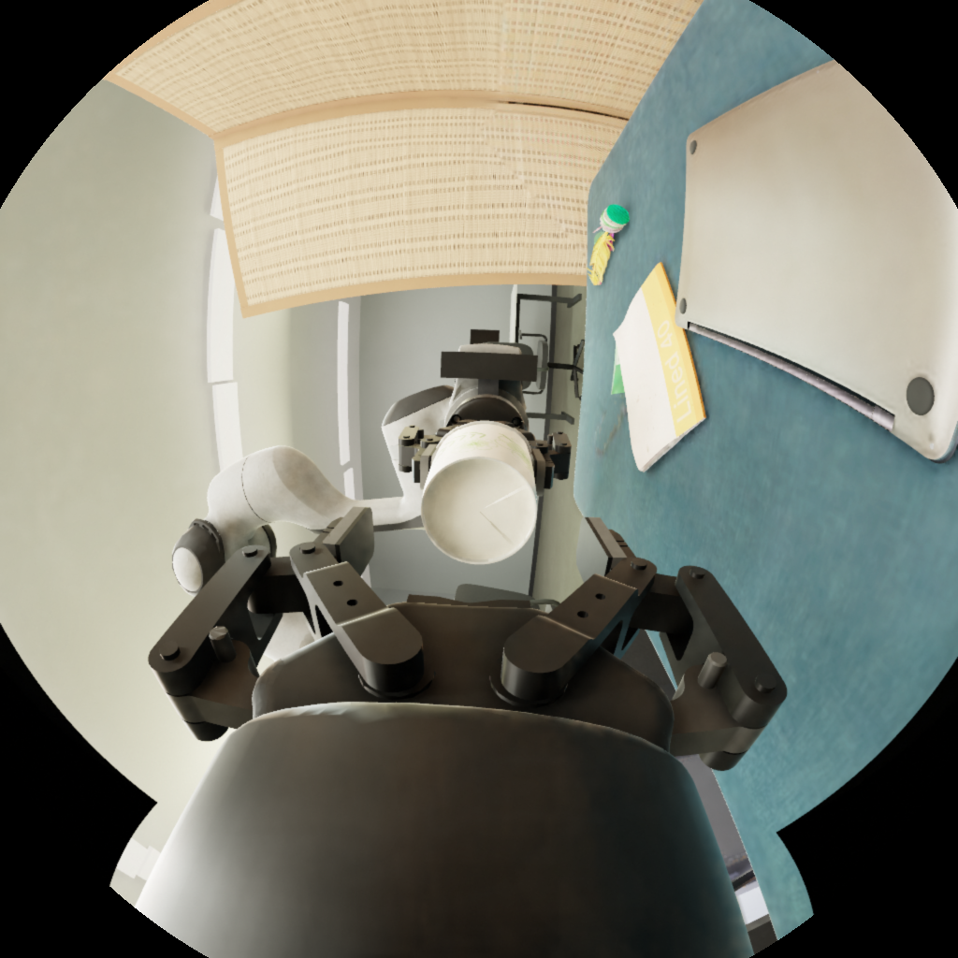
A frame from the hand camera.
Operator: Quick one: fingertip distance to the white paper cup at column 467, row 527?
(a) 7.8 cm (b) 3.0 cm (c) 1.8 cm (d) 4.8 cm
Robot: (c) 1.8 cm
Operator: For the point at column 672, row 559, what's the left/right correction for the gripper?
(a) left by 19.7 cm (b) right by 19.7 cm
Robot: (b) right by 19.7 cm
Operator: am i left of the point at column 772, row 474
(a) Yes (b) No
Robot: (a) Yes
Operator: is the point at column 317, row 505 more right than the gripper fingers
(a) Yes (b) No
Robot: (b) No
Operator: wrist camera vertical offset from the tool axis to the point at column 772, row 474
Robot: up by 0.9 cm
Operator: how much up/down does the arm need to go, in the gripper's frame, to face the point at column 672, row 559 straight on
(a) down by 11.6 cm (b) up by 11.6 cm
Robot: (a) down by 11.6 cm
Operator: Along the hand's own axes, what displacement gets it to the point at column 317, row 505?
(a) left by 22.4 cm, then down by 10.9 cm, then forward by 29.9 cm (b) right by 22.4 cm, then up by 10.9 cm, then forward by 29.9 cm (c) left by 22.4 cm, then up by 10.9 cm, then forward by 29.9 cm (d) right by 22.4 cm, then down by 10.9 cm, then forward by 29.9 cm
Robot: (a) left by 22.4 cm, then down by 10.9 cm, then forward by 29.9 cm
